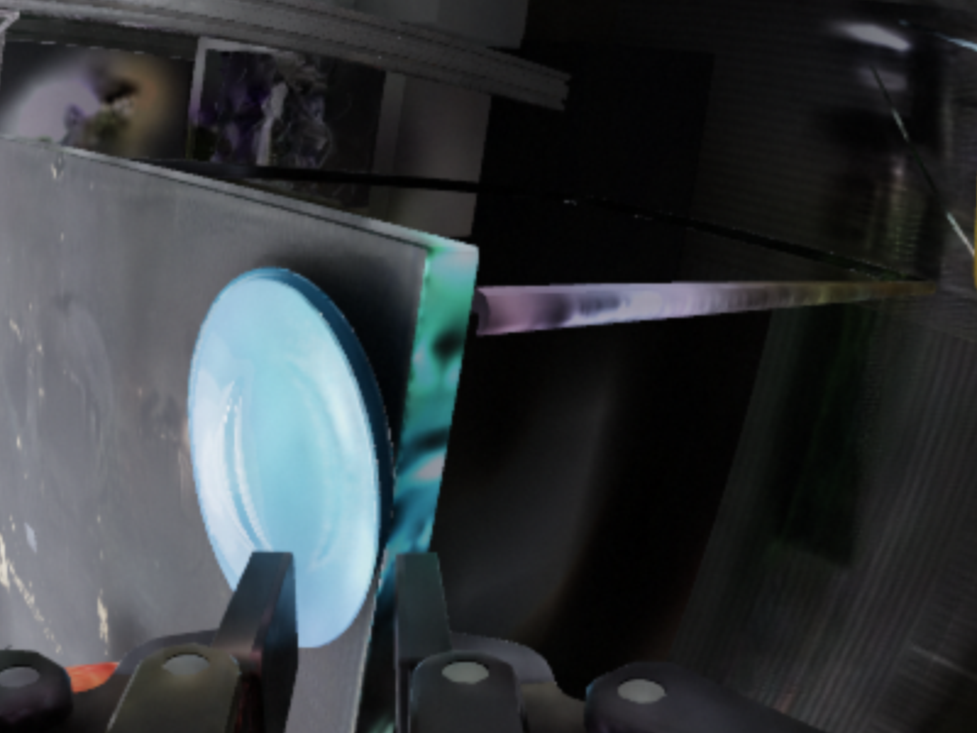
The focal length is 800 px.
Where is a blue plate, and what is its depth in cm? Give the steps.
Position in the image: (260, 482)
Edge pixels: (248, 281), (320, 644)
Span in pixels = sqrt((320 - 248)**2 + (644 - 281)**2) = 370 px
Real span ~ 9.6 cm
Distance = focal length * real span / span in pixels = 800 * 9.6 / 370 = 20.8 cm
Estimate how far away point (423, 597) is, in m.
0.11
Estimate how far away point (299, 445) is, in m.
0.20
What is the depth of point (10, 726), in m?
0.07
